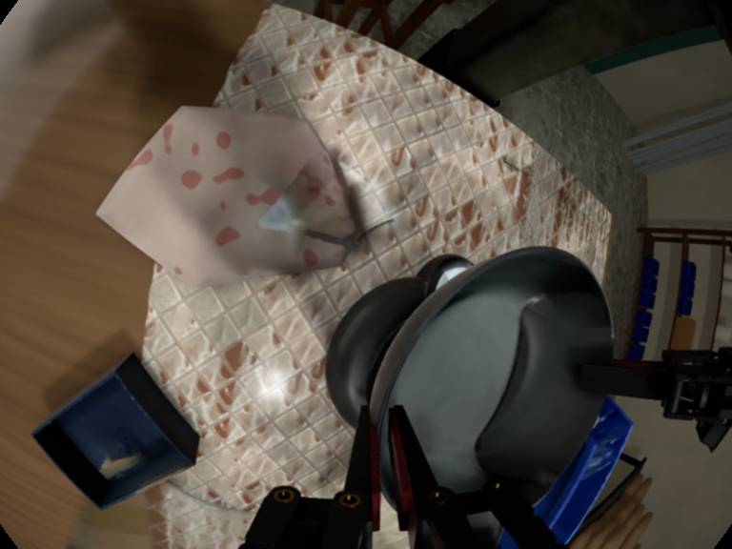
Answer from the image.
Along the camera's viewing axis, the navy tray at pixel (140,435) is 18.3 centimeters out.
The depth gap between the spot at pixel (435,302) and the farther spot at pixel (608,389) is 3.9 centimeters.
The segment joining the navy tray at pixel (140,435) and the spot at pixel (250,210) has a length of 21.1 centimeters.
The distance from the camera to the spot at pixel (123,472) is 17.4 centimeters.
Seen from the camera, the spot at pixel (319,230) lies at a depth of 22.2 centimeters.
From the viewpoint of this photo, the spot at pixel (472,358) is 20.4 centimeters away.
The z-distance from the camera to the spot at pixel (145,371) is 18.4 centimeters.
